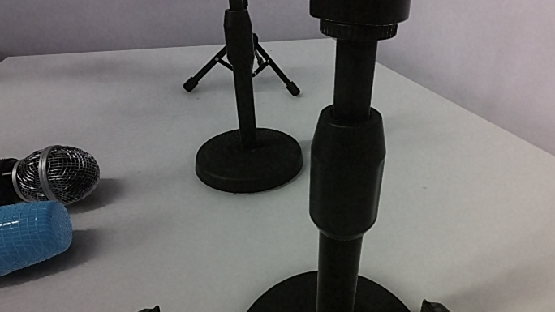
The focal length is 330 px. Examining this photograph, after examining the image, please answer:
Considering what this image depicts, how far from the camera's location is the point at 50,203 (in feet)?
0.817

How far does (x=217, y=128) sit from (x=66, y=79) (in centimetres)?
34.3

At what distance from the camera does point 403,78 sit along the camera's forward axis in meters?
0.587

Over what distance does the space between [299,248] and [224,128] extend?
22.4cm

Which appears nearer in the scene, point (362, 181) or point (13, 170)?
point (362, 181)

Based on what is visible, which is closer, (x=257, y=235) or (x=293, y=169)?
(x=257, y=235)

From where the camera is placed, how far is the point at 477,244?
241 millimetres

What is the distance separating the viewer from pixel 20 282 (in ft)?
0.805

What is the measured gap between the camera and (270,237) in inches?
10.40

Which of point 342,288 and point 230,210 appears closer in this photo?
point 342,288

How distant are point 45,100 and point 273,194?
410 mm

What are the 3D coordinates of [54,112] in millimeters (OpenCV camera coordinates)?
(-294, -59, 490)

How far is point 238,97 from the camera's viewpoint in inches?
12.41

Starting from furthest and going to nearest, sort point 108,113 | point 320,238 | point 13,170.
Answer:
point 108,113 > point 13,170 > point 320,238

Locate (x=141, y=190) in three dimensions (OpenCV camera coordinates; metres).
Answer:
(-0.123, 0.032, 0.326)

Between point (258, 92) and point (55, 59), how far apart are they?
0.448 meters

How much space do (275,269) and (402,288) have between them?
8.9cm

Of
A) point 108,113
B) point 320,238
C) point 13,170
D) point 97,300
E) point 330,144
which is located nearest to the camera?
point 330,144

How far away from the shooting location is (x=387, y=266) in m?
0.231

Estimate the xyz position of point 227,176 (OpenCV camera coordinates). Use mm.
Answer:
(-43, 19, 312)

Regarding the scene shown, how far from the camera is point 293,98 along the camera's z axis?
0.513m

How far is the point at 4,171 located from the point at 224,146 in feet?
0.561

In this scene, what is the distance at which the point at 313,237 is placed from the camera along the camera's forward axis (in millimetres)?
260
